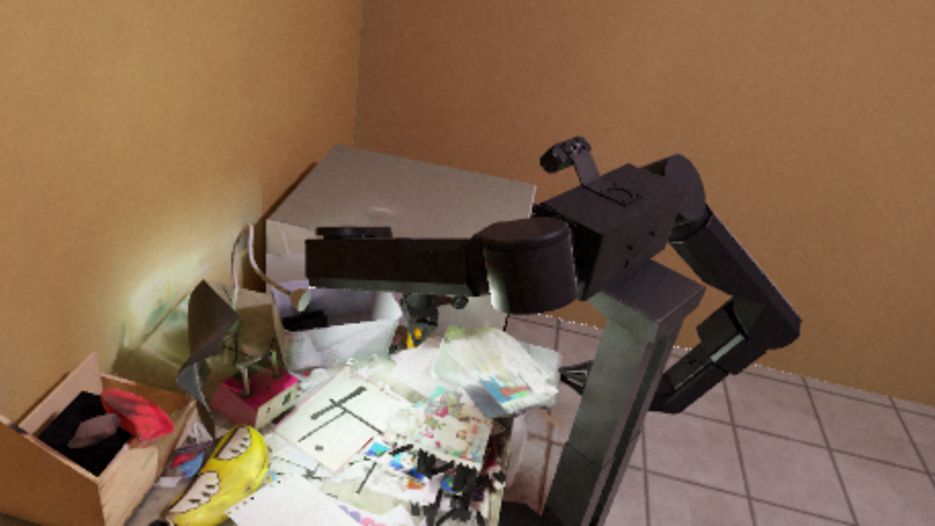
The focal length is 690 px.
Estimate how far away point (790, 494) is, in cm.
235.6
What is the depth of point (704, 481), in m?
2.359
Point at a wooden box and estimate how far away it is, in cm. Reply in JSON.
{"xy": [11, 471], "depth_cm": 102.7}
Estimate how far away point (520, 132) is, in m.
2.683
